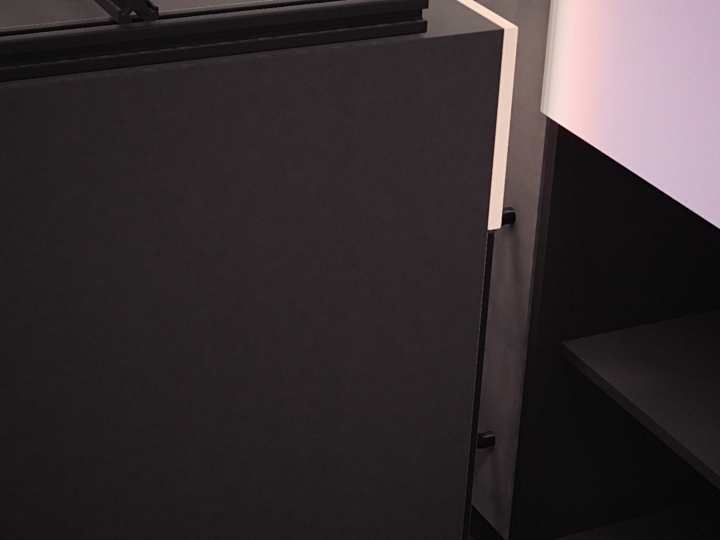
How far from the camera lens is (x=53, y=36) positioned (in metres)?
0.800

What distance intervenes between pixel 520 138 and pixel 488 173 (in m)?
0.233

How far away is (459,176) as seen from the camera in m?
0.936

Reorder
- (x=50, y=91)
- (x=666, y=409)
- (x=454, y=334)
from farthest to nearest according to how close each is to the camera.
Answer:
1. (x=666, y=409)
2. (x=454, y=334)
3. (x=50, y=91)

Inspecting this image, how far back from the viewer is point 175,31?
2.708ft

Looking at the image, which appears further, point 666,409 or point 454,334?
point 666,409

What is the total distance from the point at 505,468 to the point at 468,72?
17.09 inches

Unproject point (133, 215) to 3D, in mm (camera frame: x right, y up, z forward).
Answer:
(-111, 27, 857)

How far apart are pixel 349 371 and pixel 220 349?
3.22 inches

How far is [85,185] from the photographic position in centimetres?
83.8

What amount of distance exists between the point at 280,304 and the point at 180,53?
0.510ft

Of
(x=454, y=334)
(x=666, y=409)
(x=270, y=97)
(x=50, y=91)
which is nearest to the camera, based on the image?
(x=50, y=91)

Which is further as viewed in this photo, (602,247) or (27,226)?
(602,247)

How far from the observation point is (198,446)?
3.063 feet

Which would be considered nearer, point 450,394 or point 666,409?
point 450,394

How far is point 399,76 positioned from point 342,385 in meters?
0.179

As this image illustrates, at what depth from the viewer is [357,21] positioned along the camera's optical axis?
87.4 cm

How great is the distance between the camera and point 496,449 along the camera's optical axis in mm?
1273

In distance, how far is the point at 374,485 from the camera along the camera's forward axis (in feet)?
3.284

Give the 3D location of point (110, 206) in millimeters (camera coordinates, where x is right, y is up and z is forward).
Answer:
(-122, 31, 849)

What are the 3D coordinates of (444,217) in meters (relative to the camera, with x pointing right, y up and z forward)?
(0.046, 0.028, 0.943)

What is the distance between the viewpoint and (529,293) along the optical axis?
1193mm

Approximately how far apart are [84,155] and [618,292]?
1.630 feet
